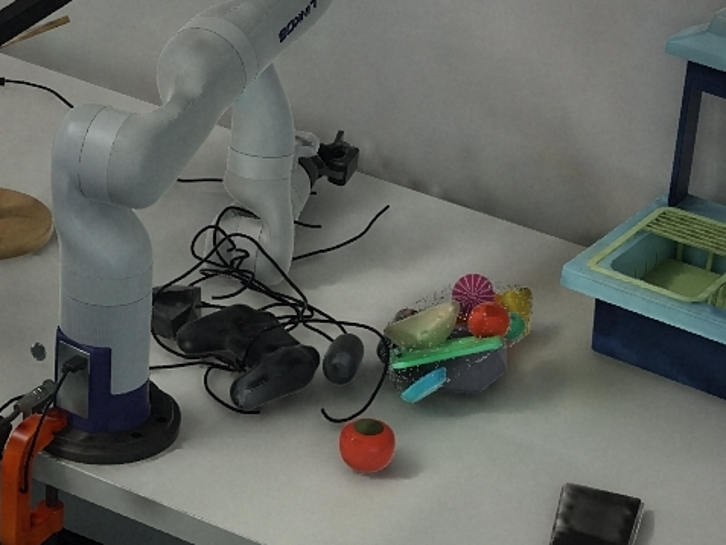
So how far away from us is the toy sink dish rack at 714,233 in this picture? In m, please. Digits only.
3.19
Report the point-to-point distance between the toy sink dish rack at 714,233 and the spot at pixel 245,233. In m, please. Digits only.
0.52
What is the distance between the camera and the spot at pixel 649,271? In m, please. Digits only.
3.21
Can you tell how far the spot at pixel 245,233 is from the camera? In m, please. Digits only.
3.19
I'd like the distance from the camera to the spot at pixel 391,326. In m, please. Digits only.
3.04
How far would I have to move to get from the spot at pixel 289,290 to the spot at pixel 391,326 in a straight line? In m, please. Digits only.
0.22
